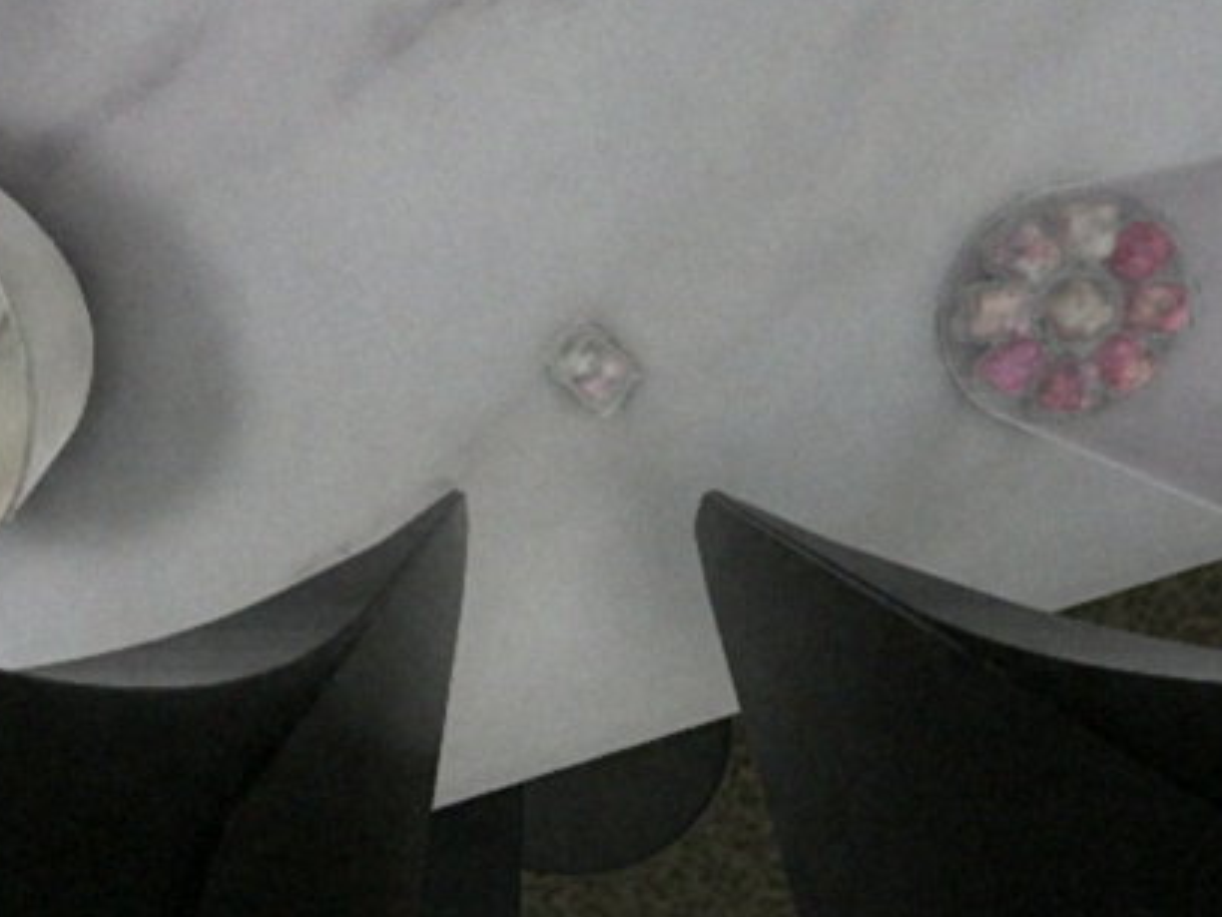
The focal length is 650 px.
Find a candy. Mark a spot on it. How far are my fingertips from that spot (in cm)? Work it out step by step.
Where the fingertips would meet: pixel (584, 509), depth: about 12.4 cm
Candy: pixel (591, 349), depth: about 17.6 cm
Forward = object depth - fingertip depth = 17.6 - 12.4 = 5.2 cm
Right of the fingertips: about 0.7 cm
Down from the fingertips: about -3.3 cm
Straight-line distance = sqrt(forward^2 + right^2 + down^2) = sqrt(5.2^2 + 0.7^2 + (-3.3)^2) = 6.2 cm
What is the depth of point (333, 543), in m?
0.198
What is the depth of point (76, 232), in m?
0.181
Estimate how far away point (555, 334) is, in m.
0.184
